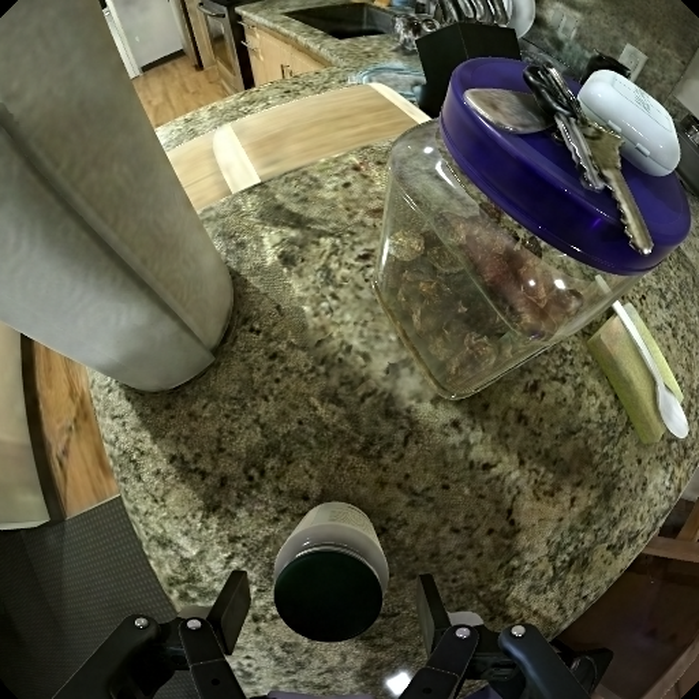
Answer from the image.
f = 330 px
Query: How far does the small white rounded block at <634, 107> lie from the point of view of this shot, in centimeters? Roughly is fine. Leave out the unit.
Result: 6
Query: What's the spatial distance between the small white rounded block at <634, 107> and the spot at <350, 184>, in centimeters? Roughly is fine. Leave out the unit.
Result: 26
Query: Work out how far the keys at <560, 108> is from the camera's viewpoint. [centimeters] Roughly is fine. Leave out the unit.
Result: 7
Query: Relative to the spot at <350, 184>, how far back does the spot at <548, 44> sit, in centimeters? Roughly is fine. Leave out the unit.
Result: 26
Query: Ranking the spot at <113, 227> and the yellow rectangular block at <636, 384> by distance from the camera, which comes out farther?
Result: yellow rectangular block at <636, 384>
Query: In this picture, how far from the camera is the spot at <234, 354>, in centimeters? Roughly is fine. Leave out the unit.
Result: 23
Query: How far away does the spot at <171, 290> sit from the point where this was shot, in centimeters? Roughly is fine. Leave out the unit.
Result: 16
